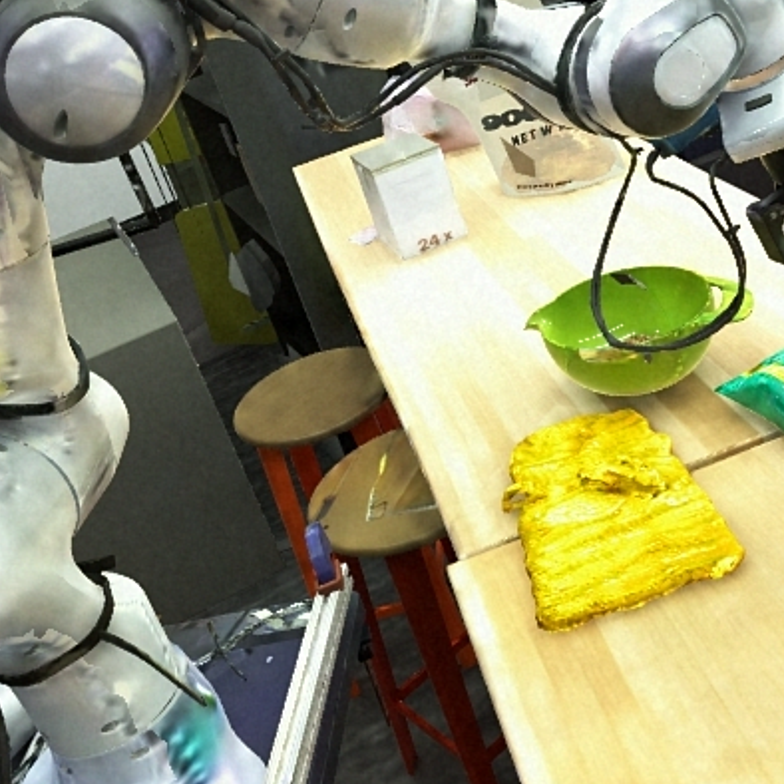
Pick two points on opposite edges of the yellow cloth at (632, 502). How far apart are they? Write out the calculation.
Physical span ≈ 16.5 cm
Edge pixels: (521, 540), (694, 481)
Span in the image = √((694 − 521)² + (540 − 481)²) = 183 px
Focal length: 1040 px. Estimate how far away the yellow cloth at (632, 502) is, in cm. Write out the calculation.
Depth = focal length × physical span ÷ span in the image = 1040 × 16.5 ÷ 183 = 93.8 cm
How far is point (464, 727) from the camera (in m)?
1.691
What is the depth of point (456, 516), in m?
1.022
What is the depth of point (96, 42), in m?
0.523
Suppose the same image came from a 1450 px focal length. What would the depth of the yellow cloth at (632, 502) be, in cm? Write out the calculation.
Depth = focal length × physical span ÷ span in the image = 1450 × 16.5 ÷ 183 = 130.7 cm
